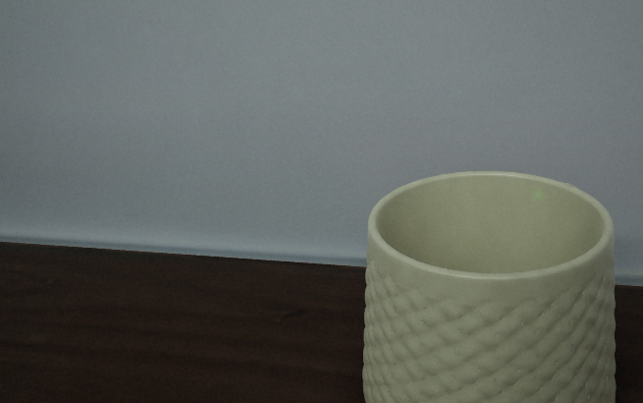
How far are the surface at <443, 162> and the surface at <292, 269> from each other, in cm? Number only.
10.7
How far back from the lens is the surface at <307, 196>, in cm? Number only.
46.6
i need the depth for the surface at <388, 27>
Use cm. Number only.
40.7
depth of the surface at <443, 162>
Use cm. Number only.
43.1
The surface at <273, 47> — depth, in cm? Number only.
43.0
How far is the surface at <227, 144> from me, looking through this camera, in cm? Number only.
46.6
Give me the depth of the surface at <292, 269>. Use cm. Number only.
42.9
